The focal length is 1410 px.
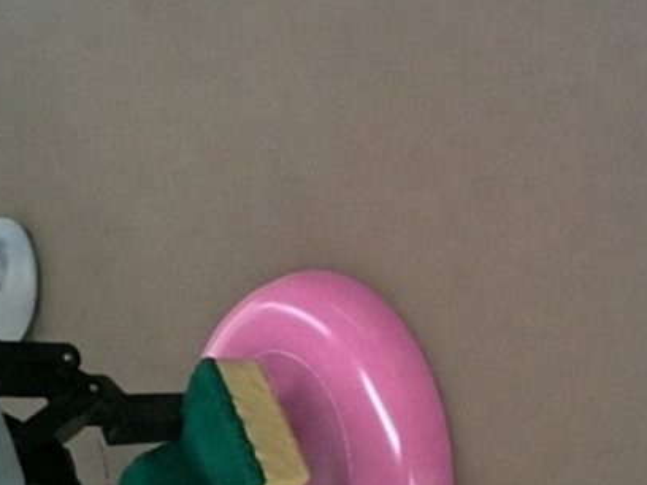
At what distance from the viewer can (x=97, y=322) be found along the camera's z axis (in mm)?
862

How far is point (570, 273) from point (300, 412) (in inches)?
6.30

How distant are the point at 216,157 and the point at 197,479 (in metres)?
0.195

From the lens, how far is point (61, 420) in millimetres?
605

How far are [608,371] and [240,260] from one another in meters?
0.256

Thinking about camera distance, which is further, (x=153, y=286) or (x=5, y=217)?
(x=5, y=217)

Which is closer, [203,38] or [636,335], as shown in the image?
[636,335]

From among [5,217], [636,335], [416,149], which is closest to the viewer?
[636,335]

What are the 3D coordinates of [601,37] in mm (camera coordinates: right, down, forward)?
(111, -82, 558)

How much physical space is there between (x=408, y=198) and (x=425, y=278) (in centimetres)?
3.8

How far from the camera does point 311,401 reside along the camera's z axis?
65.3 centimetres

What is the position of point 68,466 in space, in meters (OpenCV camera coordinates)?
(-0.108, 0.095, 0.599)

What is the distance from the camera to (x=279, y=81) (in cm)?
72.5

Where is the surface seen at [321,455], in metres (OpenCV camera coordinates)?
(-0.001, 0.098, 0.646)

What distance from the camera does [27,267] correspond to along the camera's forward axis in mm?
917

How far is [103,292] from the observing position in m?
0.858

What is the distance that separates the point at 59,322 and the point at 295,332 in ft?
0.925

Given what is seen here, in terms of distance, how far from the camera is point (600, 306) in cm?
55.3

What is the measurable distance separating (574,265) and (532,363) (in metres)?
0.047

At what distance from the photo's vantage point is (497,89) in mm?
602

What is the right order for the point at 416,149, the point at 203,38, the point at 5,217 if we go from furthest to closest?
1. the point at 5,217
2. the point at 203,38
3. the point at 416,149

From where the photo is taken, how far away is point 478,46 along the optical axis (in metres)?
0.613
